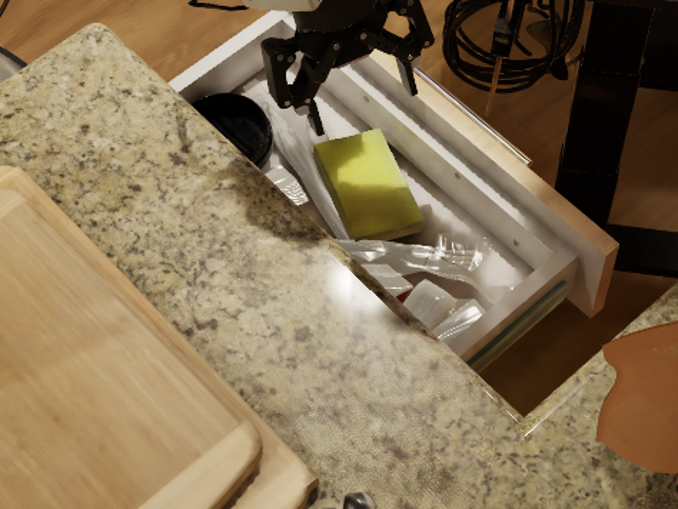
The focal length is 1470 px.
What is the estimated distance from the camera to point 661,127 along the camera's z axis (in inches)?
92.31

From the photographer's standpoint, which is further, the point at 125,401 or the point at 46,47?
the point at 46,47

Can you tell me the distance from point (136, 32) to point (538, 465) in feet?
4.982

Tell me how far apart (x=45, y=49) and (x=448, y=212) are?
4.080 feet

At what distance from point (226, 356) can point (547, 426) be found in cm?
26.6

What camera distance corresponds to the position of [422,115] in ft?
4.621

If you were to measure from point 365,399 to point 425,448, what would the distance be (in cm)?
6.4

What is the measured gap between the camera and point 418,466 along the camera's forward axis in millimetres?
1156

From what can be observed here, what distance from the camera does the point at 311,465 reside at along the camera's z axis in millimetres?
1159

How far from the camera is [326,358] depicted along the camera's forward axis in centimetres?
120.7

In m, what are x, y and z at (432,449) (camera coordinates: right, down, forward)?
(0.074, 0.154, 1.163)

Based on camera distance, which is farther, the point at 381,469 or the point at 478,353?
the point at 478,353

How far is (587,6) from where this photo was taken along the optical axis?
2477mm

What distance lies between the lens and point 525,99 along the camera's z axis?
2383mm

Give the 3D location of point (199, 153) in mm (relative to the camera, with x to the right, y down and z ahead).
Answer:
(-125, -90, 1315)

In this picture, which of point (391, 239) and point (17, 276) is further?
point (391, 239)

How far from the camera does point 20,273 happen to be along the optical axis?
1.220 metres

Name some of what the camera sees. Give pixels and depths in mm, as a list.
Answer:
- yellow green sponge [365,189]: 1403 mm
